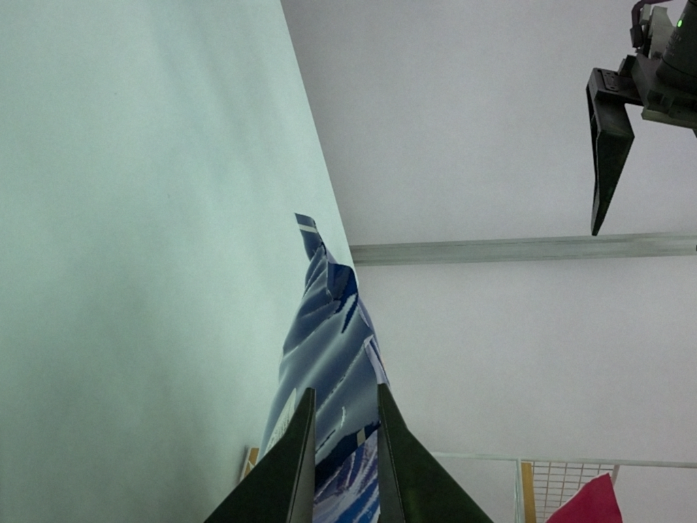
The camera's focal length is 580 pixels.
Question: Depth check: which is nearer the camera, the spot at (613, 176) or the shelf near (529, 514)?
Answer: spot at (613, 176)

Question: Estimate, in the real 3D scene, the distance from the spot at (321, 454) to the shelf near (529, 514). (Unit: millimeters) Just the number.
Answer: 335

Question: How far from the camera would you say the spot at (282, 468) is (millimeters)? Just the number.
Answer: 137

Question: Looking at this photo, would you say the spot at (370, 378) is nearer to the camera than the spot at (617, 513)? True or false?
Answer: True

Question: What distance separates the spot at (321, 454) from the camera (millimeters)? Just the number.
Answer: 176

